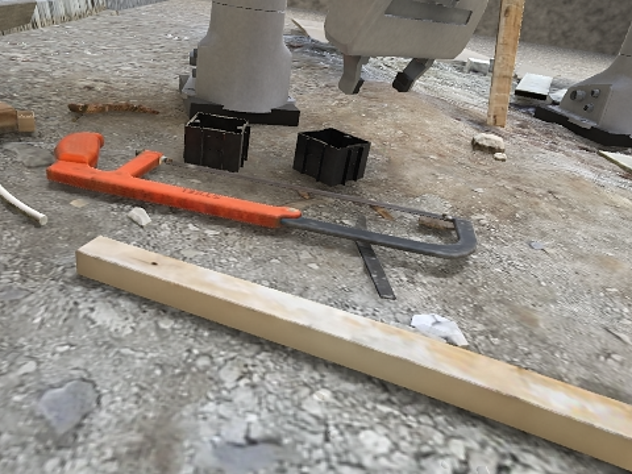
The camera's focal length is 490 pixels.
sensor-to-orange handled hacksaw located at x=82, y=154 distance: 471 millimetres
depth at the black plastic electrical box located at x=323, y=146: 554 millimetres
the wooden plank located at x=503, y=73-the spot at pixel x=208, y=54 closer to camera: the spot at pixel x=208, y=54
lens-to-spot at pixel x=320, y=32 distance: 1783 millimetres
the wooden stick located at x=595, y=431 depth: 265 millimetres
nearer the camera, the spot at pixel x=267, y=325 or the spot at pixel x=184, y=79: the spot at pixel x=267, y=325
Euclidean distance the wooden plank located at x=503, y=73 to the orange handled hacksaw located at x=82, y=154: 692 millimetres
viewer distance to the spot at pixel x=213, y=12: 692 millimetres
